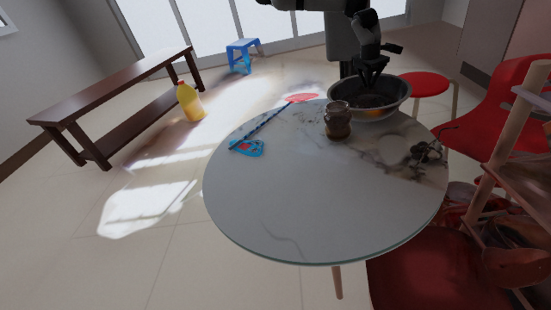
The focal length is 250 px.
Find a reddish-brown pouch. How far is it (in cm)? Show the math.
Location: (497, 261)
Edge pixels: (515, 288), (516, 249)
Span in the image = sqrt((516 - 515)^2 + (288 - 249)^2) = 39 px
True span: about 8.2 cm
Depth = focal length * true span / span in the image = 250 * 8.2 / 39 = 52.6 cm
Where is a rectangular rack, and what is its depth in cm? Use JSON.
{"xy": [538, 211], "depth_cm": 46.0}
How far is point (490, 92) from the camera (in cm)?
102.2
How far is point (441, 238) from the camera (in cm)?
64.3
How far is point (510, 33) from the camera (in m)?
1.303
